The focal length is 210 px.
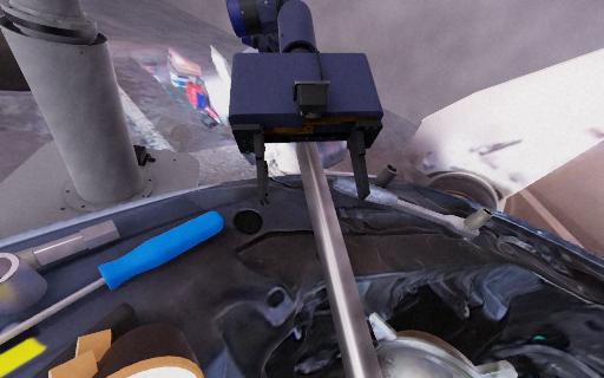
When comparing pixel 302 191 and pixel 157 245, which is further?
pixel 302 191

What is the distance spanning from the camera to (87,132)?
1.806ft

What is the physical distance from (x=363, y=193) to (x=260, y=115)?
0.117m

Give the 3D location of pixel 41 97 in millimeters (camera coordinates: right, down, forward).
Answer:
(-600, -211, 480)

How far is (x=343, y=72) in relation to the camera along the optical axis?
0.215 metres

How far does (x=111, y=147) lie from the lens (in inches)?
24.00

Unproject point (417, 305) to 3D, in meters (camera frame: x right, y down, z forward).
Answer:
(0.180, 0.182, 0.325)

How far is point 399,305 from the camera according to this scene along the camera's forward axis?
0.324m

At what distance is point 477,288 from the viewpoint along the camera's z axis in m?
0.332

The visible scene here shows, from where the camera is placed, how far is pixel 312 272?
230 mm

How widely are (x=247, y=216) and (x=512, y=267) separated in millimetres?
397

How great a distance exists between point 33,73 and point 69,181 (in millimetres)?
428

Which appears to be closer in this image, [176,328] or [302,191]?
[176,328]

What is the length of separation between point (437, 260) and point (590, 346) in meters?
0.259

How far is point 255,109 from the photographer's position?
0.190 metres

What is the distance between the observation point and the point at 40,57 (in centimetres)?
42.6

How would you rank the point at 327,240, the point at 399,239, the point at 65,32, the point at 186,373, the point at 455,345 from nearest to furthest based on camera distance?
the point at 186,373 → the point at 327,240 → the point at 399,239 → the point at 455,345 → the point at 65,32

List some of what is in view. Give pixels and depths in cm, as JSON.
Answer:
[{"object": "ratchet", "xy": [437, 217], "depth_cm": 34.1}, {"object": "blue screwdriver", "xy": [165, 243], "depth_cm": 18.1}, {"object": "long silver pipe", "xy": [319, 207], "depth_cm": 25.3}, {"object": "metal socket", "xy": [383, 180], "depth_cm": 38.3}]
